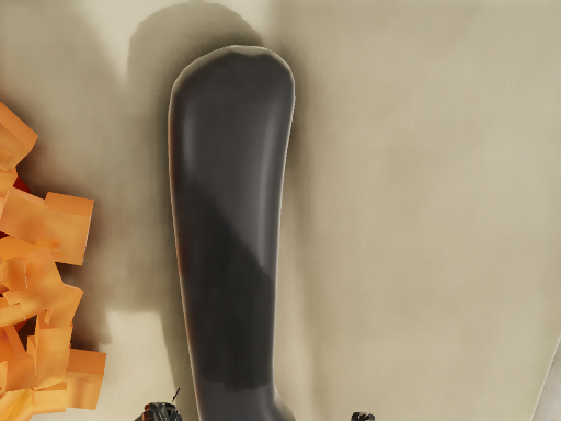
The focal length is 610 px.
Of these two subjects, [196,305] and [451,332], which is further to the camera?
[451,332]

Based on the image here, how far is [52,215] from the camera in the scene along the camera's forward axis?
3.68 inches

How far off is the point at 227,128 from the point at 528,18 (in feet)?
0.174

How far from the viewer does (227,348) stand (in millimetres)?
103

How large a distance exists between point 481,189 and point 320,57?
40mm

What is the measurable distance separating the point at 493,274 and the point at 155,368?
0.069m

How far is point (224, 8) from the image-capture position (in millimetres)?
90

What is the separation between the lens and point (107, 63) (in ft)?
0.297

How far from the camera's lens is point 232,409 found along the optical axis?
11.1 centimetres

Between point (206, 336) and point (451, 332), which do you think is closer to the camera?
point (206, 336)

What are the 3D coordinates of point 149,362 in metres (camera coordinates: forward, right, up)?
(0.117, -0.025, -0.029)

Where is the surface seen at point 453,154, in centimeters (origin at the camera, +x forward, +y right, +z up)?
(10.7, 3.0, 1.0)

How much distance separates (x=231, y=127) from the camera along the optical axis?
8.4 centimetres

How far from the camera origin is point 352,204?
0.356ft

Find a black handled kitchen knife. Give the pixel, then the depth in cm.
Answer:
(236, 162), 8.7 cm

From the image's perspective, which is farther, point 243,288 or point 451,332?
point 451,332

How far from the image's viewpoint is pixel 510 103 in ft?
0.344

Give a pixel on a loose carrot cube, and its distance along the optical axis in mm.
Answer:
[83, 390], 110 mm
